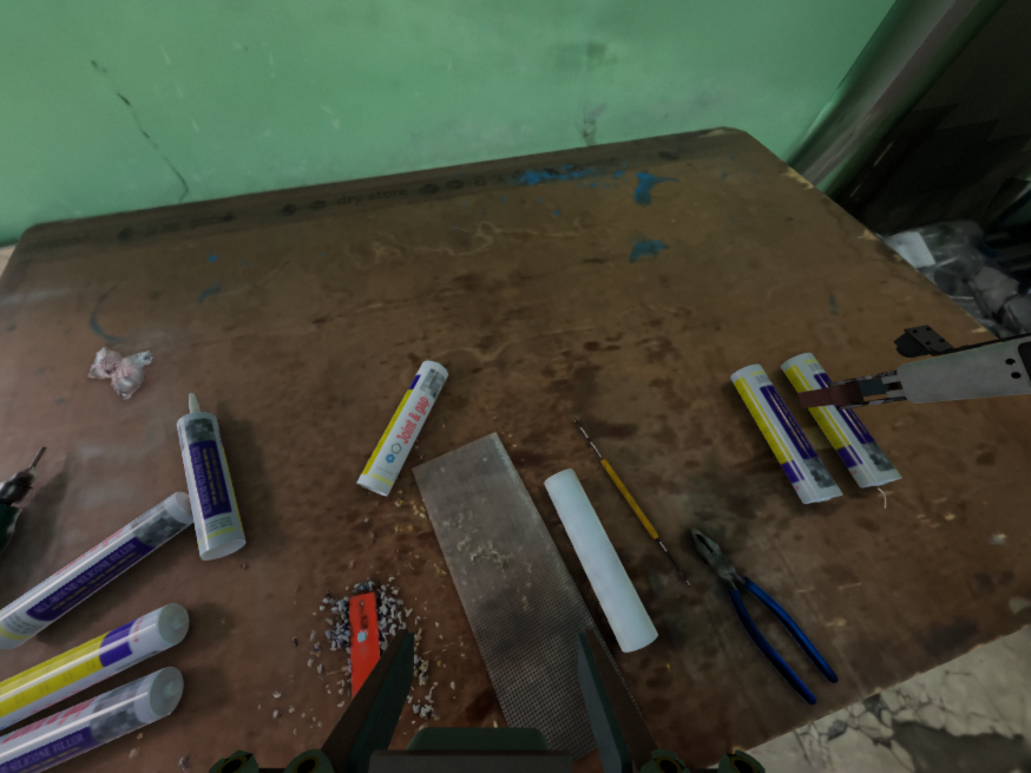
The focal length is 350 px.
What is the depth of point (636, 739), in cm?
9.9
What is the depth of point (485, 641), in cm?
43.4
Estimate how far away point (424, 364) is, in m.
0.580
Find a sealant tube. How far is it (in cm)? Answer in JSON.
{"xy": [135, 699], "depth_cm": 37.3}
